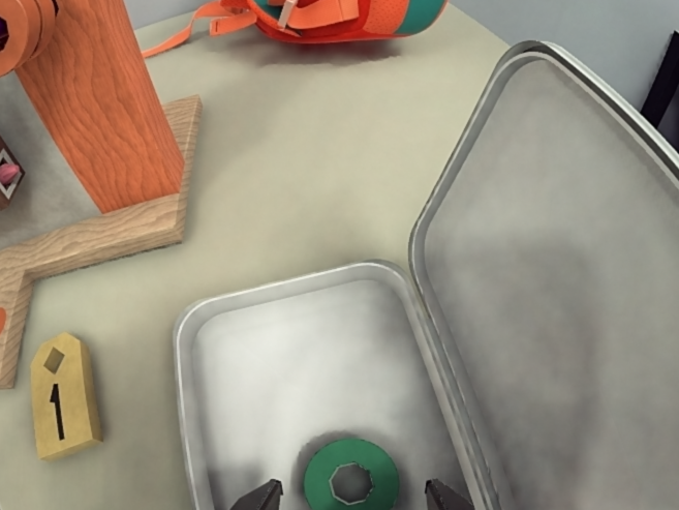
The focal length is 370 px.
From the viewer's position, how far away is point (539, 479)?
0.08 m

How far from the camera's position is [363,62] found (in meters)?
0.28

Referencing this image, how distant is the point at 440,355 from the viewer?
0.11 metres

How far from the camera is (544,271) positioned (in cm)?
8.2

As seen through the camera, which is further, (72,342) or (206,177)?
(206,177)

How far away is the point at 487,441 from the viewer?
0.312ft

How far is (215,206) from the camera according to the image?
193mm

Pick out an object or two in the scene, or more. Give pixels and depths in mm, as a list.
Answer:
- tag (74, 414): 119 mm
- orange ring (17, 45): 72 mm
- green ring (322, 483): 99 mm

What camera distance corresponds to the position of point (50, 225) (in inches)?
6.79

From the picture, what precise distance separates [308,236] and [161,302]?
0.253ft

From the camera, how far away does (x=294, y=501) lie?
10.4 centimetres

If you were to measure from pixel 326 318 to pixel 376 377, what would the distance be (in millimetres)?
30

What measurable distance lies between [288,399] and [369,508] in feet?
0.16

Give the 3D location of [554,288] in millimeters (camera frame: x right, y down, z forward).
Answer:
(52, 8, 79)

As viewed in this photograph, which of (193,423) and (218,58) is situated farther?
(218,58)

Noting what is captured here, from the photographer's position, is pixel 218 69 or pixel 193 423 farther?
pixel 218 69

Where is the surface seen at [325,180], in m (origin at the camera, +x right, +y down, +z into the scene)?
(-0.008, -0.040, 0.198)

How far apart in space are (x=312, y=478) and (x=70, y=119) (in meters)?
0.18
